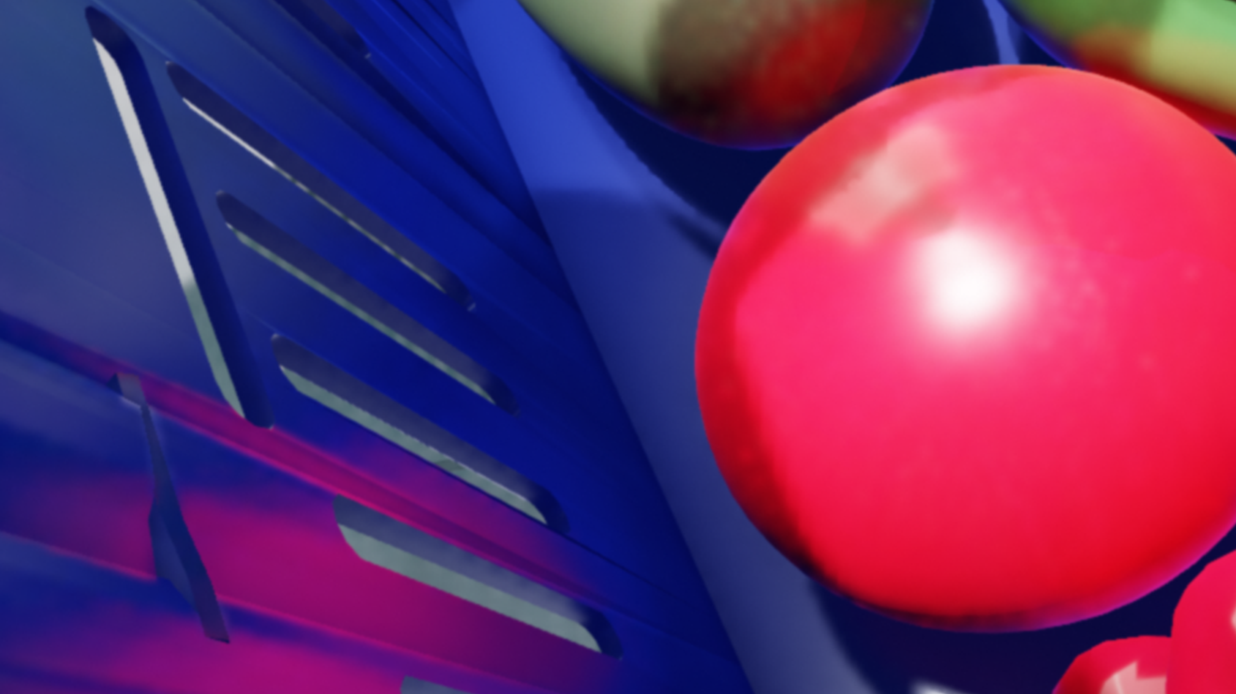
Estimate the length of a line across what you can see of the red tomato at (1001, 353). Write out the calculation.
True span: about 6.0 cm
Endpoints: (1001, 64), (1001, 632)
Span in pixels = 632 - 64 = 568 px
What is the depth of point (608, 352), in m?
0.223
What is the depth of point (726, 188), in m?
0.230
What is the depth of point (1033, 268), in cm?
14.8
